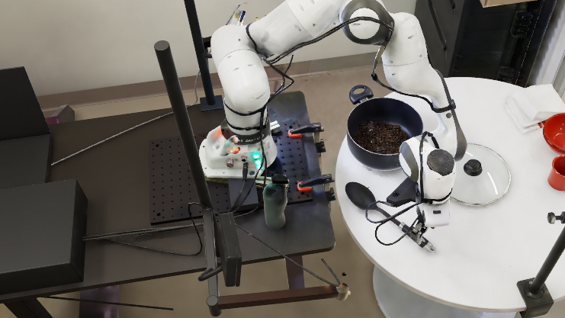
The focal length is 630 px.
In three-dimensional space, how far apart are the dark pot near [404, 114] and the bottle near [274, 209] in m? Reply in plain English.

roughly 0.67m

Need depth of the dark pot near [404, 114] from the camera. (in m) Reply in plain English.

Somewhere near 2.08m.

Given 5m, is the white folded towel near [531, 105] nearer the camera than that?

yep

